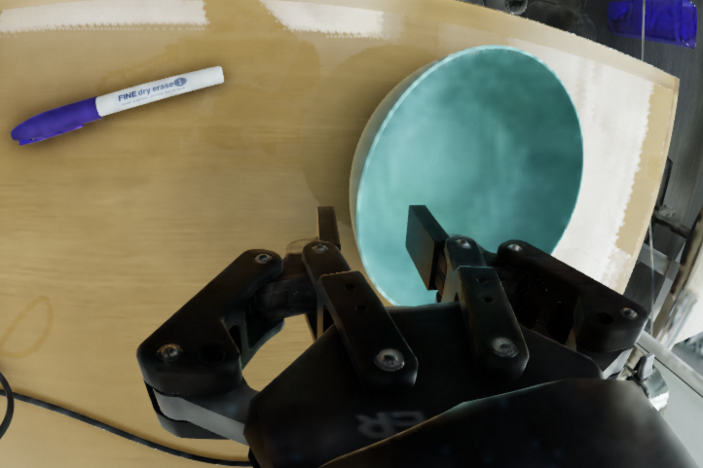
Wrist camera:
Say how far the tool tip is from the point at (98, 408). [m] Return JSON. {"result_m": 0.307}
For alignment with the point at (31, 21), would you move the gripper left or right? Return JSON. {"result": "left"}
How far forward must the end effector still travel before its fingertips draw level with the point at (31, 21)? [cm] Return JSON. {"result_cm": 4.8}
